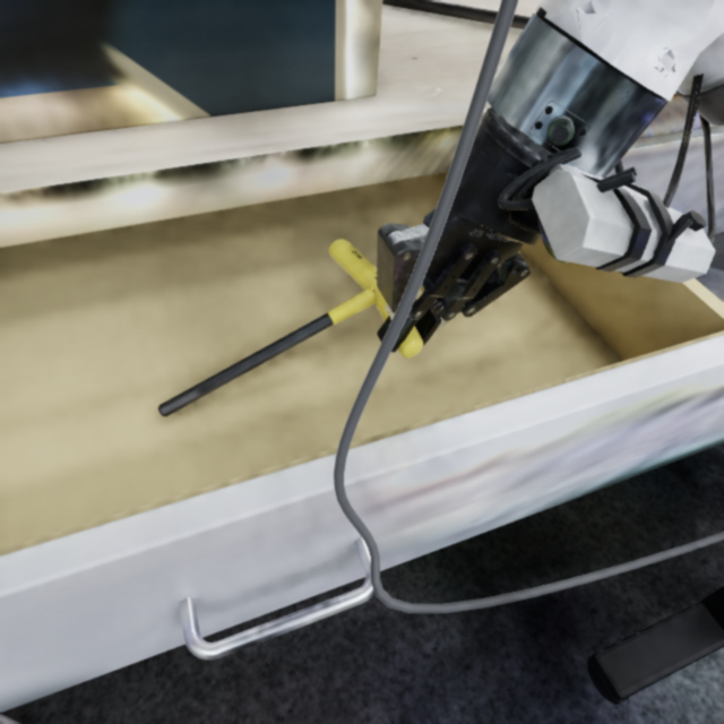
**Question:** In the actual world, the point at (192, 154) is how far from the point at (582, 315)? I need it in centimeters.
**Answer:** 37.2 cm

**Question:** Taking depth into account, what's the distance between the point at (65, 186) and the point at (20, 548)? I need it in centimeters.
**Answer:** 22.0 cm

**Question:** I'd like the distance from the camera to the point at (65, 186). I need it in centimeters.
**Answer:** 34.6 cm

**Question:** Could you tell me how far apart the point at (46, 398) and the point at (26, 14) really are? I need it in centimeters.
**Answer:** 26.7 cm

